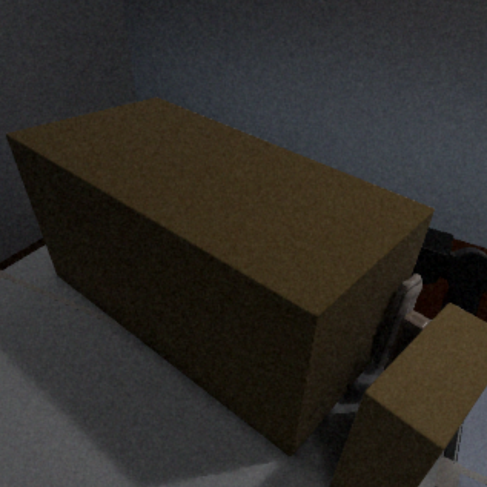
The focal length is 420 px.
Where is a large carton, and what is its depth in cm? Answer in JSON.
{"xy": [197, 211], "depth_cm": 53.8}
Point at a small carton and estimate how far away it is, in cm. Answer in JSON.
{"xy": [400, 429], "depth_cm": 41.3}
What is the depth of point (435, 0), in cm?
154.2
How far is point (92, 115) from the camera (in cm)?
74.2
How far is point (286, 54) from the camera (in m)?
1.881
